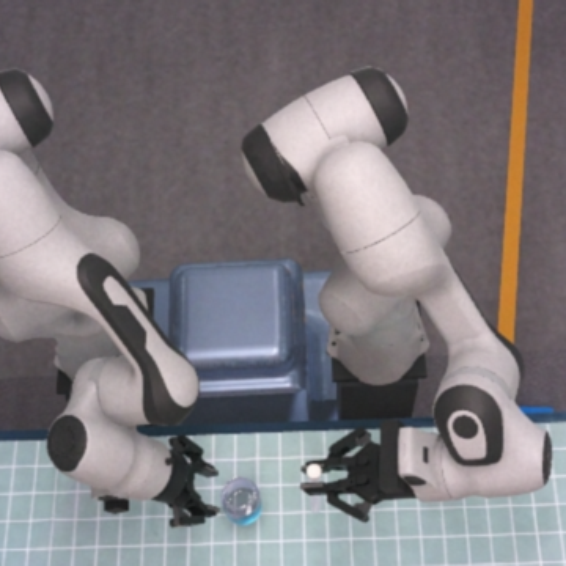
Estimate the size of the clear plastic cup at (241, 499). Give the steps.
True size ~ 7.8 cm
Edge pixels: (241, 476), (241, 524)
Size in the image = 524 - 476 = 48 px
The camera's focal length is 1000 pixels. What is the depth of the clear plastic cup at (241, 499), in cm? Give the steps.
Distance = focal length * true size / size in the image = 1000 * 7.8 / 48 = 162.5 cm
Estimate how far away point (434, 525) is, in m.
1.685
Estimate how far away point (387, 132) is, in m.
1.229
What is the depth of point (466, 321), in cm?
130.7
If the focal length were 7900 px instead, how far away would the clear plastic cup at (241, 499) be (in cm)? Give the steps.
Distance = focal length * true size / size in the image = 7900 * 7.8 / 48 = 1283.8 cm
